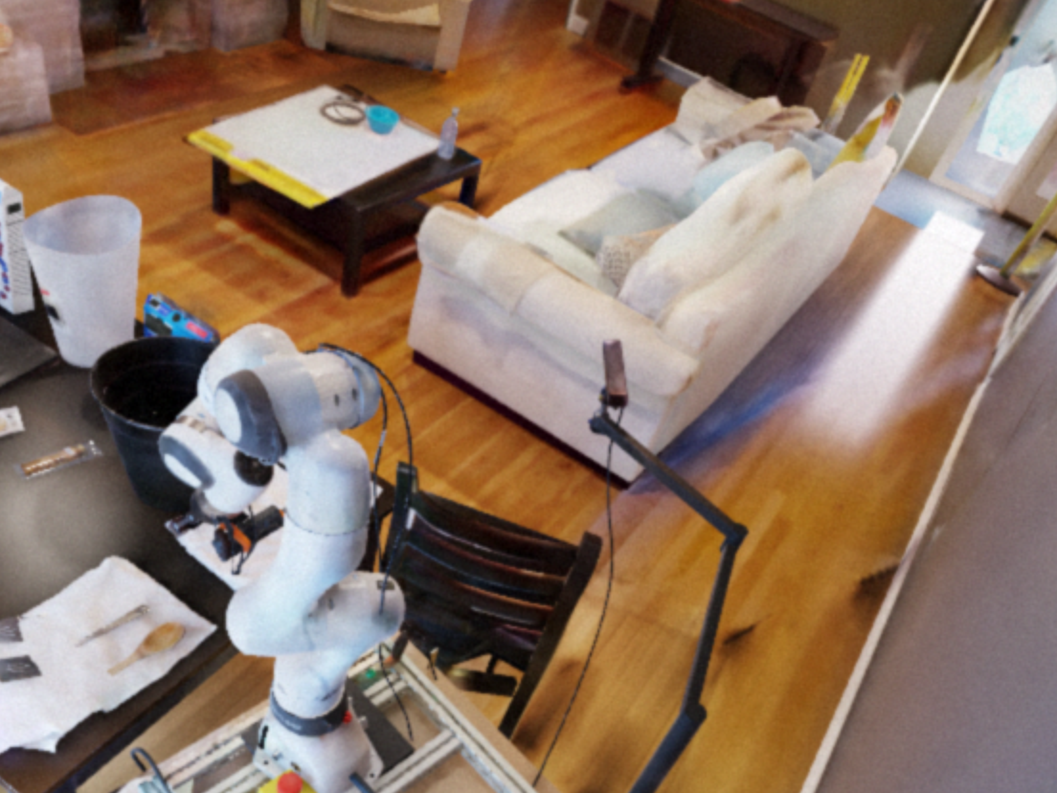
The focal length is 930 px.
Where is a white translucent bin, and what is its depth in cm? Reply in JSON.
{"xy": [79, 288], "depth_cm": 191.9}
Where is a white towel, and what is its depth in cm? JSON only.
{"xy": [79, 680], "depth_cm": 154.4}
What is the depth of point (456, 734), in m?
1.66
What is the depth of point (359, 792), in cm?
152.0
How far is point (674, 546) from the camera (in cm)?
329.6
